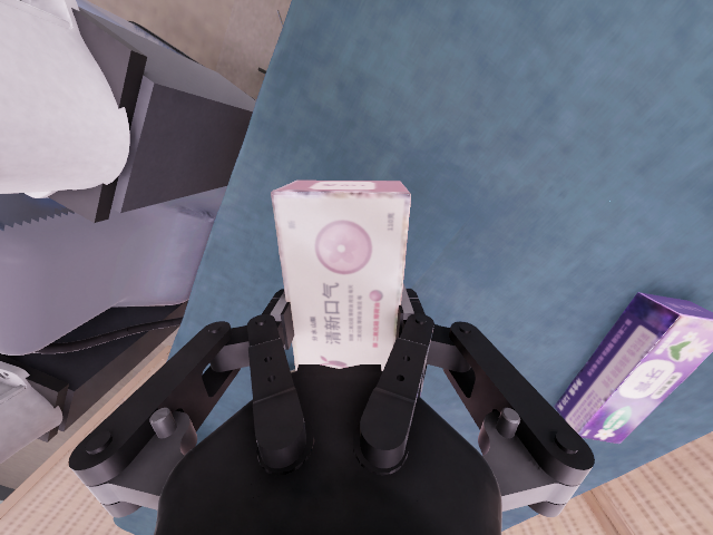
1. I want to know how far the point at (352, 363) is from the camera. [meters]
0.148 m
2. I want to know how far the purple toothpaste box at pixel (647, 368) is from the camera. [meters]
0.260 m
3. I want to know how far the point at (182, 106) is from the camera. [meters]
0.263 m
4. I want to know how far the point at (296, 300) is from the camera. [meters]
0.131 m
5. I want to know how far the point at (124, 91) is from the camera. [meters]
0.212 m
